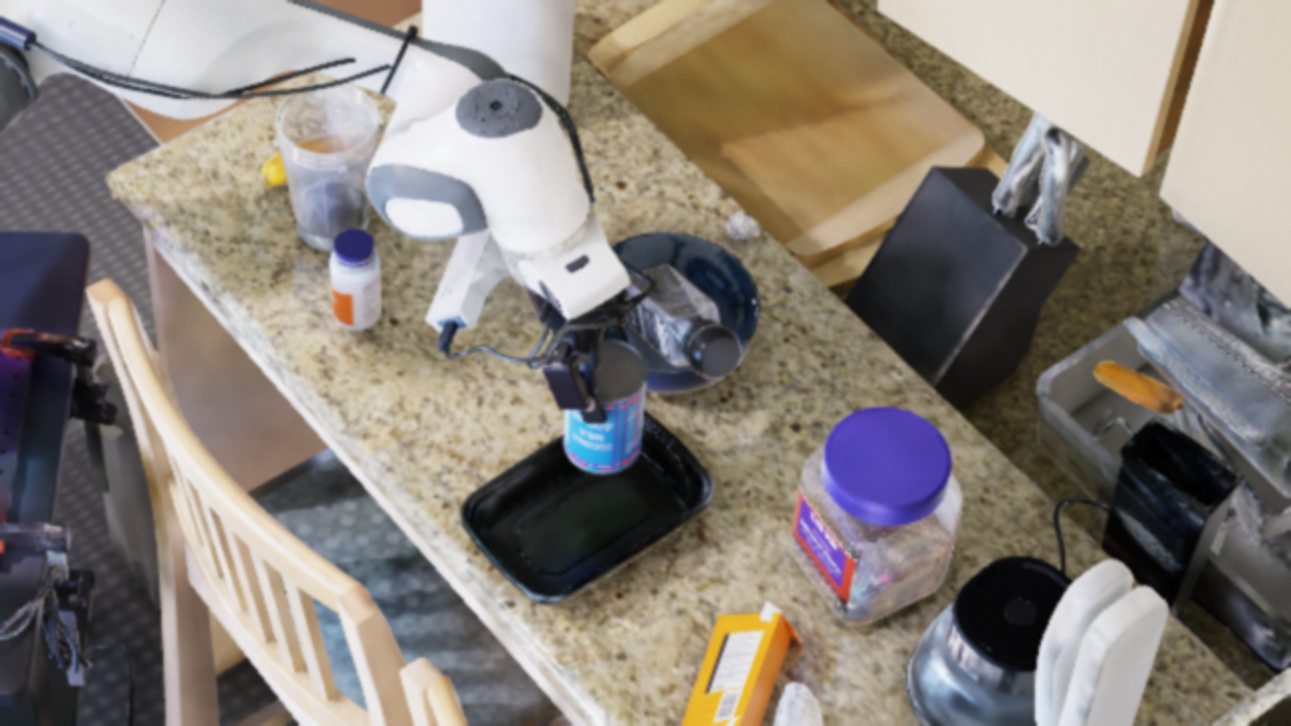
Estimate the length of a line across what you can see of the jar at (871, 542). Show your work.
Actual size: about 14.7 cm
Opposite edges: (792, 526), (949, 558)
Size in pixels = sqrt((949 - 792)^2 + (558 - 526)^2) = 160 px
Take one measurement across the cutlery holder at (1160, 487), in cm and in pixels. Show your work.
Actual size: about 10.4 cm
Opposite edges: (1113, 491), (1214, 538)
Size in pixels = sqrt((1214 - 1113)^2 + (538 - 491)^2) = 111 px
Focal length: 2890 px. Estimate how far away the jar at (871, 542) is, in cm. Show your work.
Depth = focal length * actual size / size in pixels = 2890 * 14.7 / 160 = 265.5 cm
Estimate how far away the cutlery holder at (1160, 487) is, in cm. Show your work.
Depth = focal length * actual size / size in pixels = 2890 * 10.4 / 111 = 270.8 cm
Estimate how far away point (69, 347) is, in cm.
305.5
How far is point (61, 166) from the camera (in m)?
4.225
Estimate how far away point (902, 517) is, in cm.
255.2
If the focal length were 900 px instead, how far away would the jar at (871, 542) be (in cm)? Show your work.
Depth = focal length * actual size / size in pixels = 900 * 14.7 / 160 = 82.7 cm
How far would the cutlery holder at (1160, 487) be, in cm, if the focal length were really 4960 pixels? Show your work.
Depth = focal length * actual size / size in pixels = 4960 * 10.4 / 111 = 464.7 cm
